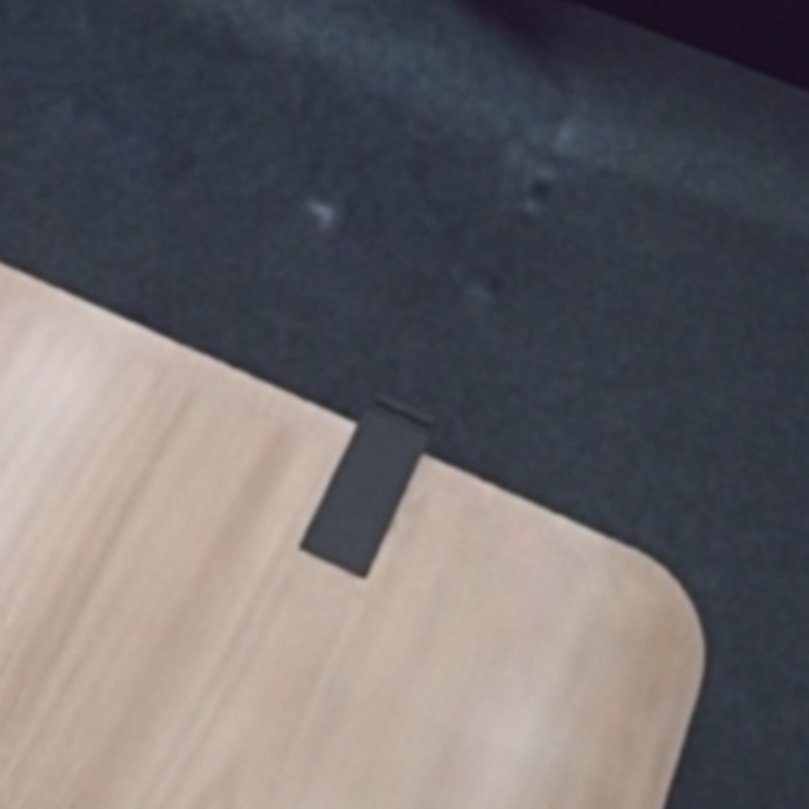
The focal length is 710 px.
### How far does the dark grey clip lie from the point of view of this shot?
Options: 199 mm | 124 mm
199 mm

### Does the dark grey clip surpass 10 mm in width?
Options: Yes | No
Yes

